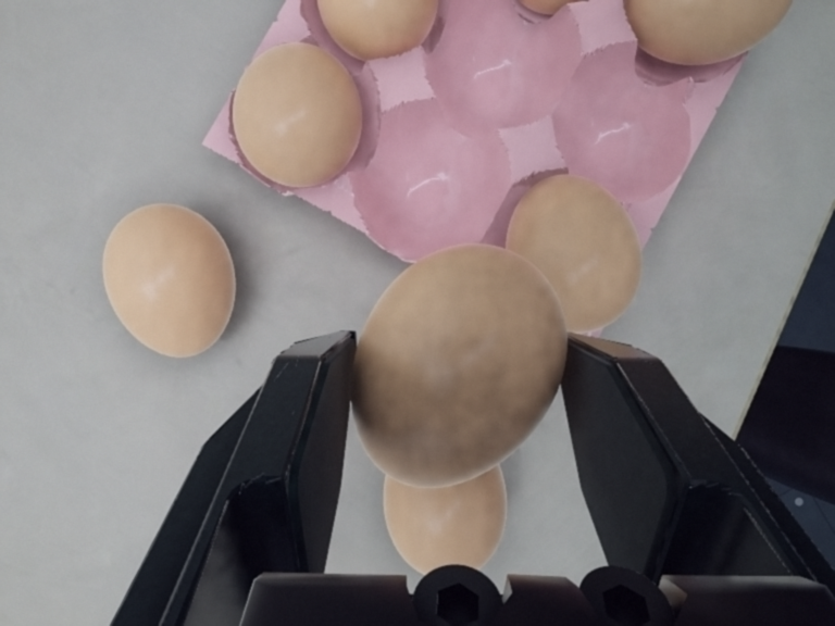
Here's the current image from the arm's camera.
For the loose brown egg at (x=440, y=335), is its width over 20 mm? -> Yes
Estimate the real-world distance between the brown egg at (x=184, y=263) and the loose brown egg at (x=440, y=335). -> 10.7 cm
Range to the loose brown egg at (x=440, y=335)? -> 8.9 cm
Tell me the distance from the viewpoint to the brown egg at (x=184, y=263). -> 16.4 cm
